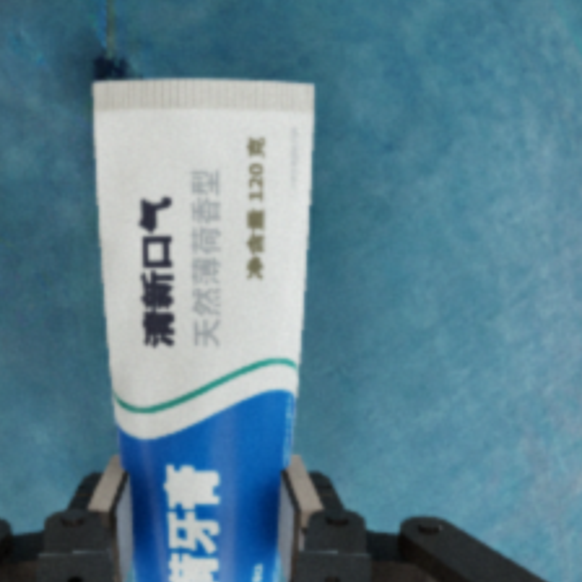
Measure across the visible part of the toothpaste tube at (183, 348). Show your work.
Actual size ≈ 4.8 cm
Edge pixels: (109, 348), (301, 348)
Apparent size = 301 − 109 = 192 px
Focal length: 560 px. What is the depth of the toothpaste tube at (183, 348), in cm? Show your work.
Distance = focal length × actual size / apparent size = 560 × 4.8 / 192 = 14.0 cm
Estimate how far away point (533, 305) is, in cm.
20.2
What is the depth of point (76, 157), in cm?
19.0
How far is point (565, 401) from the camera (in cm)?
21.0
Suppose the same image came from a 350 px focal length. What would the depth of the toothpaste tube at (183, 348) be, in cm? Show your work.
Distance = focal length × actual size / apparent size = 350 × 4.8 / 192 = 8.8 cm
